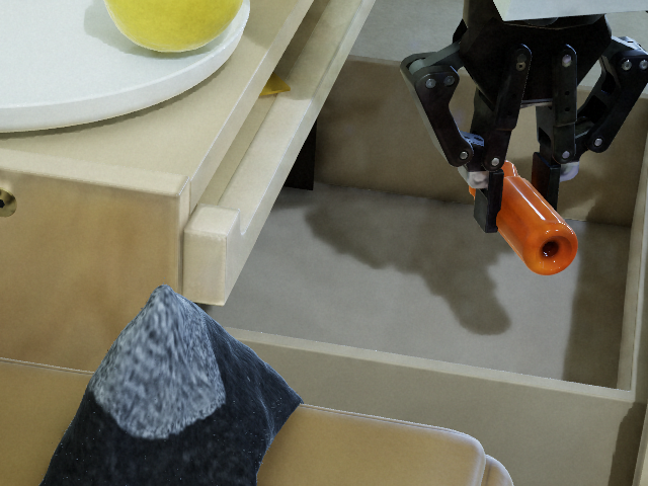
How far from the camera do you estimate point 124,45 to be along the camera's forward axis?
2.740 ft

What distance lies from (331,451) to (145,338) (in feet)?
0.323

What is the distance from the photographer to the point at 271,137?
0.846 m

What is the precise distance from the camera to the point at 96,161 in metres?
0.740

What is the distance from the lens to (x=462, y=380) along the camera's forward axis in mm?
763

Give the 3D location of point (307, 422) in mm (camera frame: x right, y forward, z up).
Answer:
(-6, 634, -69)

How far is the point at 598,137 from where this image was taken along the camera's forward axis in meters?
0.879

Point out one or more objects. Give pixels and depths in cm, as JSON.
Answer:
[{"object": "orange screwdriver", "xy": [522, 201], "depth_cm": 87.7}]

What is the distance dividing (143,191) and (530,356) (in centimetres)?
30.9

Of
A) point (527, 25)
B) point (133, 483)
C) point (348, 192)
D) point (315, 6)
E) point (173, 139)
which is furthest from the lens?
point (348, 192)

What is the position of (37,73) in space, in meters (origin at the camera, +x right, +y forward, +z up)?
(-0.138, 0.800, 0.082)

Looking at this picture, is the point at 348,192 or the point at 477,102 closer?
the point at 477,102

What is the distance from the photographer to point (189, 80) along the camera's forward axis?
31.02 inches

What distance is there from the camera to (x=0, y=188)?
0.728m

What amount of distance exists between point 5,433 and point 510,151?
51.9 cm

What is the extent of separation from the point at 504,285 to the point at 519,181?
0.390ft

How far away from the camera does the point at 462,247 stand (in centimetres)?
103.9

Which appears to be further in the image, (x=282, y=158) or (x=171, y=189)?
(x=282, y=158)
